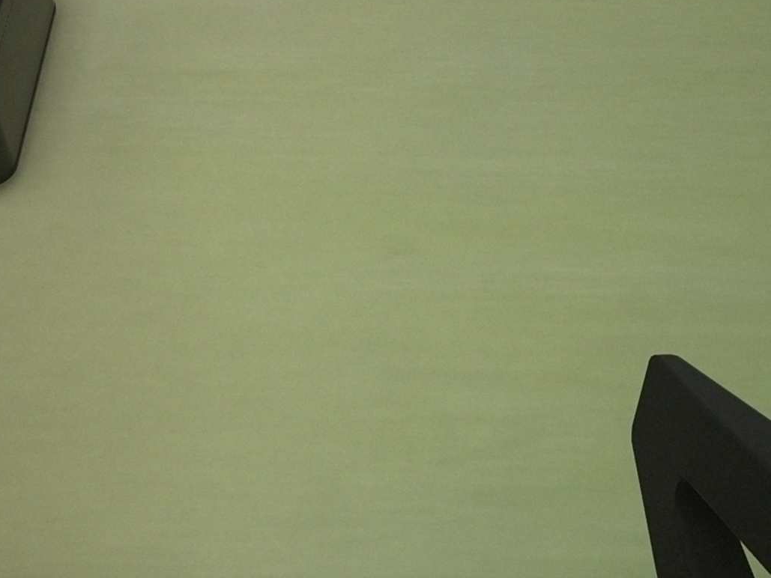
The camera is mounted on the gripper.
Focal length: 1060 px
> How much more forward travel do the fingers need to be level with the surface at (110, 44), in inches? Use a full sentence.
The approach depth from the fingertips to the surface at (110, 44) is about 15.2 inches.
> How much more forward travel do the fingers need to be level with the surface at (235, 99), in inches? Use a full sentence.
The approach depth from the fingertips to the surface at (235, 99) is about 13.8 inches.
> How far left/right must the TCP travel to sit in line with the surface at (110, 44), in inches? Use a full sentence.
The horizontal offset in the image from the tool tip to the surface at (110, 44) is 3.4 inches left.
